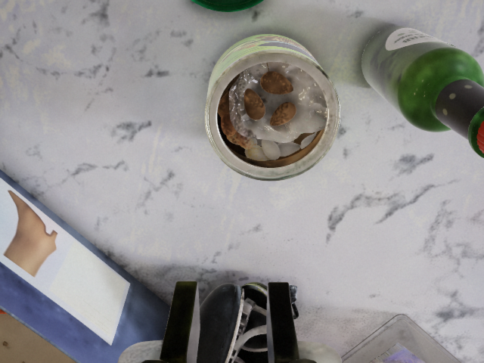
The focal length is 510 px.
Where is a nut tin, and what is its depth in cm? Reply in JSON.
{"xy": [224, 104], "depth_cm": 34.4}
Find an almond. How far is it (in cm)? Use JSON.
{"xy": [273, 83], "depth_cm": 33.4}
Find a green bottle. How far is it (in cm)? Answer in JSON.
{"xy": [423, 91], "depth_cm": 27.7}
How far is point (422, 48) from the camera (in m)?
0.291
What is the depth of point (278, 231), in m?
0.434
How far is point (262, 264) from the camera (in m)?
0.447
